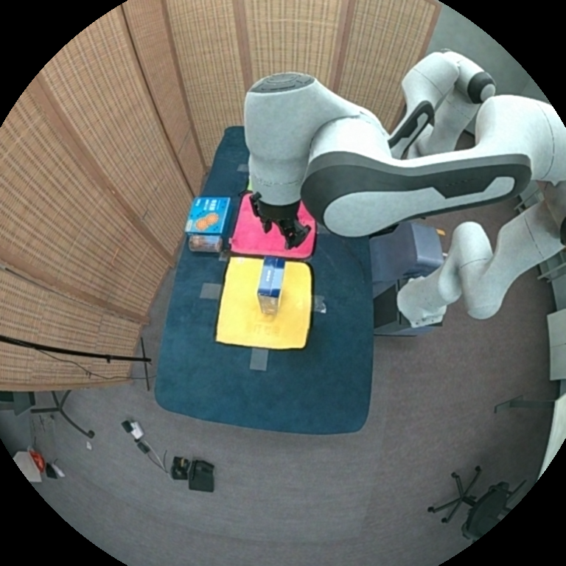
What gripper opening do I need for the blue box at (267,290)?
About 55 mm.
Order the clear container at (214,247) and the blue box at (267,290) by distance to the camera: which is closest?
The blue box.
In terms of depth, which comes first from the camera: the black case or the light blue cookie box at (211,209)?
The light blue cookie box.
